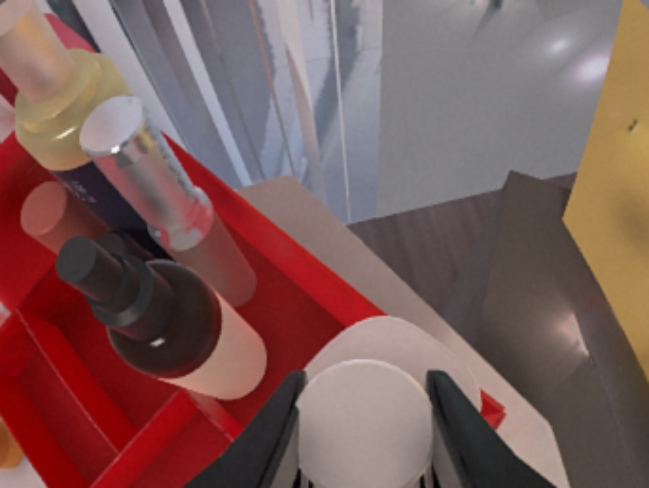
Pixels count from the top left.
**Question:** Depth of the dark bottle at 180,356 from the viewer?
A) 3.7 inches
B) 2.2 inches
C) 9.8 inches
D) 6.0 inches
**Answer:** D

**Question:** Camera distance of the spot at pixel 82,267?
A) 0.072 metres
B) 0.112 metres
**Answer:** B

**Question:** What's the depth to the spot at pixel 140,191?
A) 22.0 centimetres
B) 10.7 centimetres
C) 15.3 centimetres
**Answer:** C

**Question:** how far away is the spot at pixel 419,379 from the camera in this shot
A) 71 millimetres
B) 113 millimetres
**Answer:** B

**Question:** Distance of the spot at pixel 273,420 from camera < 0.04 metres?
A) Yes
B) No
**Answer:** B

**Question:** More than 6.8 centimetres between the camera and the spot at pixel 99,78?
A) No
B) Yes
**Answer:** B

